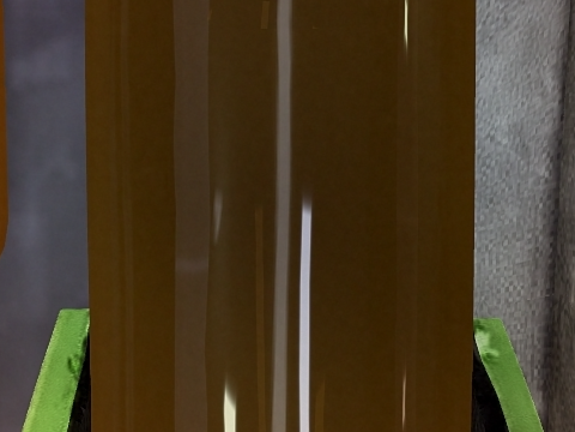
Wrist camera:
direct distance the surface at column 561, row 148–the surface at column 28, row 250: 0.121 m.
direct distance the surface at column 566, row 16–the surface at column 64, row 370: 0.140 m.
direct distance the surface at column 49, row 370–the surface at column 573, row 83: 0.134 m.
more remote of the surface at column 64, row 370 and the surface at column 28, row 250: The surface at column 28, row 250.
range to the surface at column 49, row 370: 0.122 m.
camera depth of the surface at column 573, row 83: 0.201 m.
distance camera to the surface at column 561, row 148: 0.205 m.
